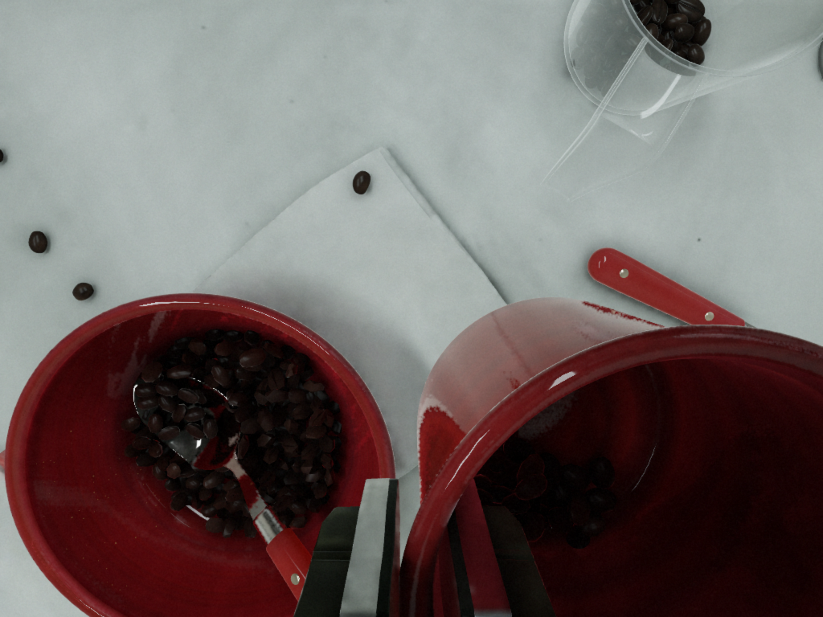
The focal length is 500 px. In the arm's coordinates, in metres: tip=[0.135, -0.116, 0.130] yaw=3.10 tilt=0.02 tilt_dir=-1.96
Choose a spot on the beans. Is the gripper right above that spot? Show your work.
Beans: at (309, 467)
Spot straight below the gripper: (413, 344)
Error right in the image ≈ -0.054 m
Error up in the image ≈ -0.062 m
Image right, in the arm's axes = (cos(yaw), sin(yaw)) = (cos(3.10), sin(3.10)) = (-0.999, 0.042)
Image up, in the arm's axes = (-sin(yaw), cos(yaw)) = (-0.042, -0.999)
Move = error right × image right + error up × image up = -0.054 × (-0.999, 0.042) + (-0.062) × (-0.042, -0.999) = (0.057, 0.060) m
New position = tip + move = (0.135, -0.116) + (0.057, 0.060) = (0.192, -0.056) m
Distance to move = √(0.057² + 0.060²) = 0.083 m
Lined up (within 0.02 m)? 0.083 ≥ 0.02, so no
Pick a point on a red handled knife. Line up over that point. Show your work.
Red handled knife: at (690, 307)
Spot straight below the gripper: (413, 344)
Error right in the image ≈ 0.139 m
Error up in the image ≈ 0.020 m
Image right, in the arm's axes = (cos(yaw), sin(yaw)) = (cos(3.10), sin(3.10)) = (-0.999, 0.042)
Image up, in the arm's axes = (-sin(yaw), cos(yaw)) = (-0.042, -0.999)
Move = error right × image right + error up × image up = 0.139 × (-0.999, 0.042) + 0.020 × (-0.042, -0.999) = (-0.140, -0.014) m
New position = tip + move = (0.135, -0.116) + (-0.140, -0.014) = (-0.005, -0.130) m
Distance to move = √((-0.140)² + (-0.014)²) = 0.141 m
Lined up before moving (within 0.02 m)? 0.141 ≥ 0.02, so no
